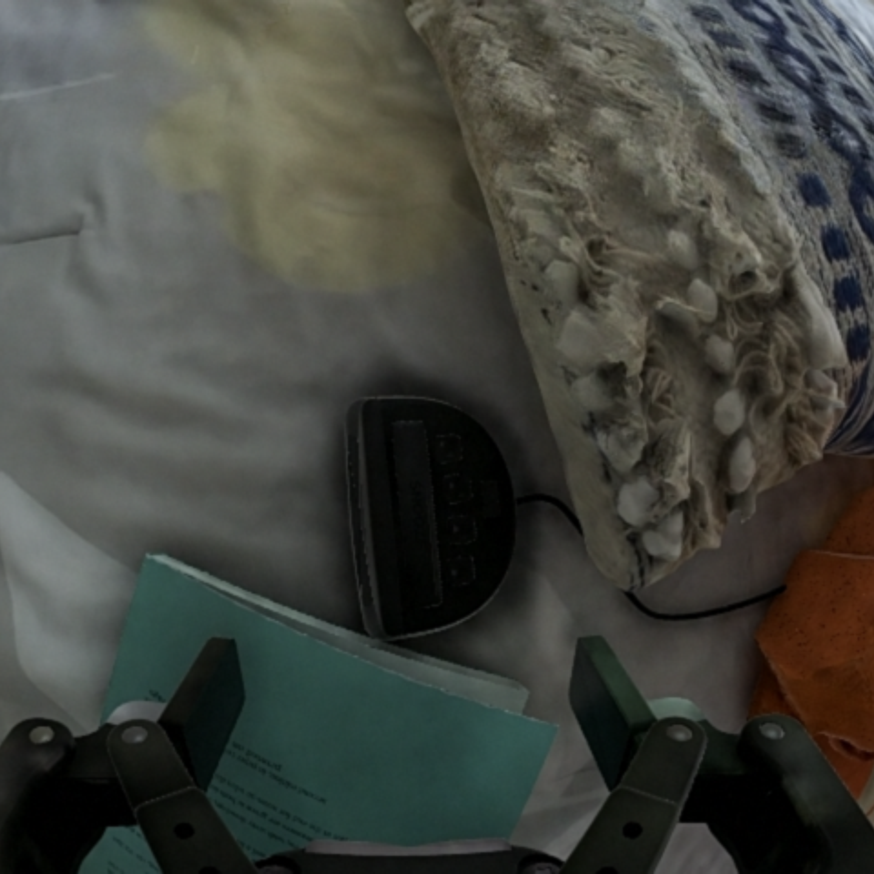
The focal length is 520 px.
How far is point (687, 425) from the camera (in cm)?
14.7
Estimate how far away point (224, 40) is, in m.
0.263
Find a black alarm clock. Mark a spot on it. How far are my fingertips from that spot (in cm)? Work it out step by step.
Where the fingertips would meet: at (406, 647), depth ≈ 13.4 cm
Black alarm clock: at (414, 558), depth ≈ 18.2 cm
Forward = object depth − fingertip depth = 18.2 − 13.4 = 4.8 cm
Right of the fingertips ≈ 0.3 cm
Down from the fingertips ≈ -1.4 cm
Distance = √(forward² + right² + down²) = √(4.8² + 0.3² + (-1.4)²) = 5.0 cm
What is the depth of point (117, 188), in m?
0.235
